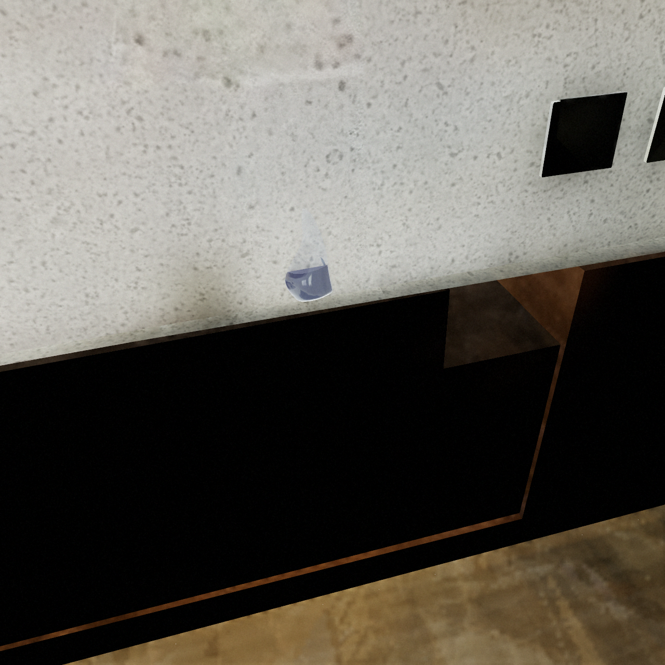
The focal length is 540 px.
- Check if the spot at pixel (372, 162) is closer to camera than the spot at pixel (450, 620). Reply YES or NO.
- YES.
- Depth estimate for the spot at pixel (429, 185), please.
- 81.0 centimetres.
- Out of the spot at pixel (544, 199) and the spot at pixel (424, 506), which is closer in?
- The spot at pixel (544, 199).
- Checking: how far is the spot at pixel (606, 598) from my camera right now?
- 131.2 centimetres.
